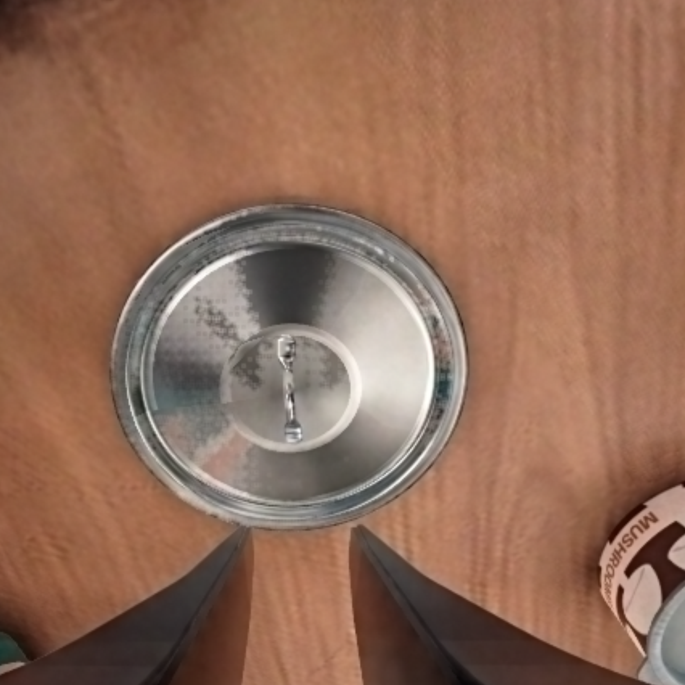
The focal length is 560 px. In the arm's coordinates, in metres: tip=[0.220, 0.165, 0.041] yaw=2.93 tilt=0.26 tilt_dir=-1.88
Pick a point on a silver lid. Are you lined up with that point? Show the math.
Silver lid: at (335, 407)
Spot straight below the gripper: (296, 436)
Offset right in the image: about 0.011 m
Offset up in the image: about 0.010 m
Image right, in the arm's axes = (cos(yaw), sin(yaw)) = (cos(2.93), sin(2.93)) = (-0.978, 0.210)
Image up, in the arm's axes = (-sin(yaw), cos(yaw)) = (-0.210, -0.978)
Move = offset right * image right + offset up * image up = 0.011 * (-0.978, 0.210) + 0.010 * (-0.210, -0.978) = (-0.013, -0.007) m
New position = tip + move = (0.220, 0.165) + (-0.013, -0.007) = (0.207, 0.158) m
Distance to move = sqrt((-0.013)^2 + (-0.007)^2) = 0.015 m
Lined up (within 0.02 m)? 0.015 < 0.02, so yes
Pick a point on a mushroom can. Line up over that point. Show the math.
Mushroom can: at (672, 545)
Spot straight below the gripper: (296, 436)
Offset right in the image: about 0.110 m
Offset up in the image: about -0.031 m
Image right, in the arm's axes = (cos(yaw), sin(yaw)) = (cos(2.93), sin(2.93)) = (-0.978, 0.210)
Image up, in the arm's axes = (-sin(yaw), cos(yaw)) = (-0.210, -0.978)
Move = offset right * image right + offset up * image up = 0.110 * (-0.978, 0.210) + (-0.031) * (-0.210, -0.978) = (-0.101, 0.053) m
New position = tip + move = (0.220, 0.165) + (-0.101, 0.053) = (0.119, 0.218) m
Distance to move = sqrt((-0.101)^2 + 0.053^2) = 0.114 m
Lined up already (within 0.02 m)? 0.114 >= 0.02, so no
